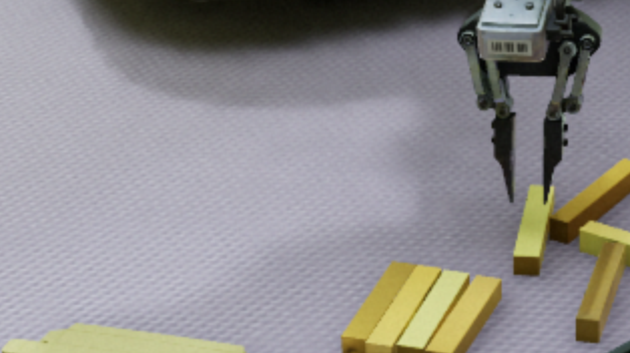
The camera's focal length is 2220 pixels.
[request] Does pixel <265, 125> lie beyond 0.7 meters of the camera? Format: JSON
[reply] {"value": true}
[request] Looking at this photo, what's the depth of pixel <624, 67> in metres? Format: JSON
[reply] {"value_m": 1.76}
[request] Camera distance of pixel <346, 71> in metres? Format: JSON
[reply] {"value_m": 1.78}
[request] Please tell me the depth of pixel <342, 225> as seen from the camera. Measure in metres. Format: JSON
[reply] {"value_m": 1.55}
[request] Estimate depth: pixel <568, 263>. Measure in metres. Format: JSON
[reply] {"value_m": 1.48}
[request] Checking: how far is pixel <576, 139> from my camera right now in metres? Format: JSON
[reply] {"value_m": 1.65}
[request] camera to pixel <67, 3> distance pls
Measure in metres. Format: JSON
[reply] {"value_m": 1.94}
